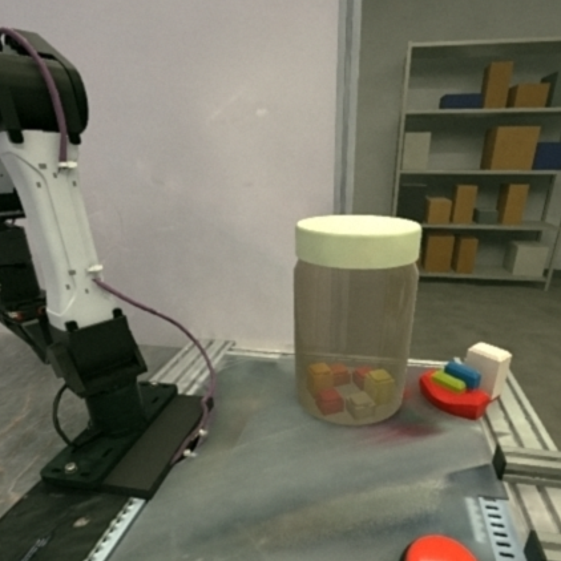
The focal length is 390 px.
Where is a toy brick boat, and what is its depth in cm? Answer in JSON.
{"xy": [468, 388], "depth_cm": 56.0}
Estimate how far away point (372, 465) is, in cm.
46.9
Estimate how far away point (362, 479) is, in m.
0.450
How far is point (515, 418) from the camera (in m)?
0.559
